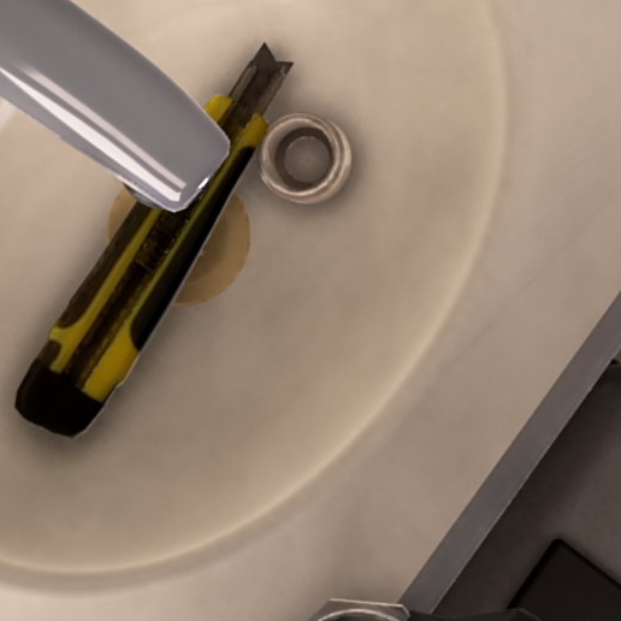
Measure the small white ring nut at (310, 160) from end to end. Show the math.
Real size: about 3.6 cm
Edge pixels: (263, 137), (346, 178)
Size in pixels = sqrt((346 - 263)^2 + (178 - 137)^2) = 93 px
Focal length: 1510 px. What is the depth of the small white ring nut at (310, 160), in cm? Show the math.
Depth = focal length * real size / size in pixels = 1510 * 3.6 / 93 = 58.5 cm
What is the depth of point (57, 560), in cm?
51.8
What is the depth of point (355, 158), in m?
0.60
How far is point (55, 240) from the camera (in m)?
0.60
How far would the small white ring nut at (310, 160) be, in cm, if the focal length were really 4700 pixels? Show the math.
Depth = focal length * real size / size in pixels = 4700 * 3.6 / 93 = 181.9 cm
